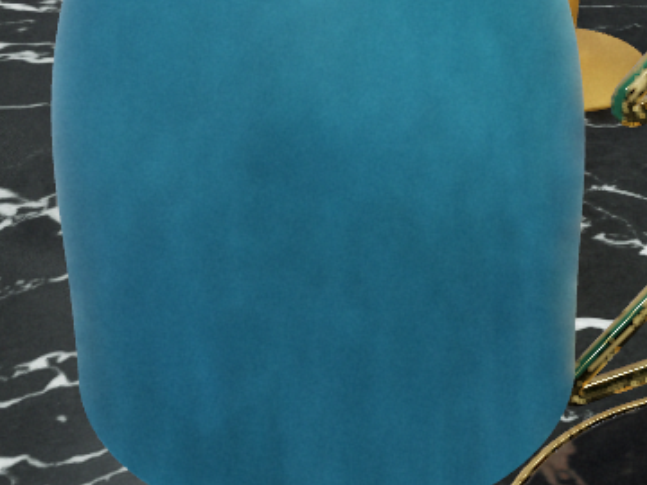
From this vantage point, how far off is the blue wine glass at (x=398, y=306) (millimeters)?
Answer: 176 millimeters
From this vantage point, how far off is the spot at pixel (x=518, y=320) (millimeters)?
Answer: 189 millimeters
From this vantage point, how far off is the spot at pixel (x=33, y=211) (millimeters)?
Answer: 525 millimeters
From this vantage point, how far off is the spot at pixel (x=31, y=266) (millimeters)?
Answer: 496 millimeters
From this vantage point, how far off is the spot at pixel (x=92, y=270) (millimeters)?
Answer: 191 millimeters
From this vantage point, how far off is the spot at pixel (x=101, y=220) (millimeters)?
Answer: 183 millimeters
How far is the spot at pixel (x=448, y=139) from me, looking through this camera (millimeters)?
Answer: 168 millimeters
